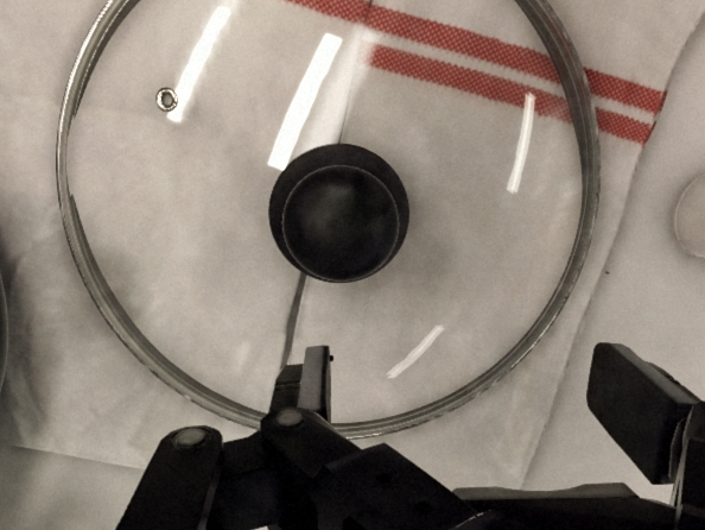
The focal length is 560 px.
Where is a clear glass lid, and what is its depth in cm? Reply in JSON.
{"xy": [439, 138], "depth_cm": 23.4}
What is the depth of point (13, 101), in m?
0.234
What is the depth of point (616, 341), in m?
0.311
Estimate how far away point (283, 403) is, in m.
0.128
